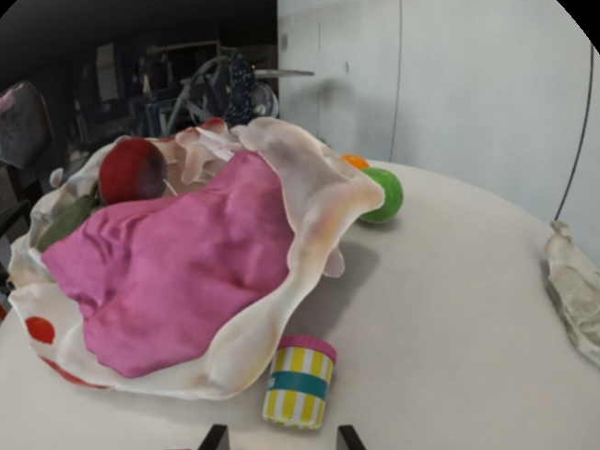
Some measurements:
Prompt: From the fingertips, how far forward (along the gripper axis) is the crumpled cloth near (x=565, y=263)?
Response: Approximately 2.9 inches.

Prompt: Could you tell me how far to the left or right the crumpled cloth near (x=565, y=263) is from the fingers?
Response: Right by 14.3 inches.

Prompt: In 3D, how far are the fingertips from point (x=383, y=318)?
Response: Approximately 5.4 inches.

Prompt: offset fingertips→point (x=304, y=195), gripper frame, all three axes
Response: Right by 0.5 inches, up by 5.2 inches and forward by 0.9 inches.

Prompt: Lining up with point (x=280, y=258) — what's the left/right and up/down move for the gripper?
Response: Left by 0.1 inches and up by 3.8 inches.

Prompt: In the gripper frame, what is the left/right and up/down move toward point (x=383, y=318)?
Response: Right by 3.4 inches and up by 2.0 inches.

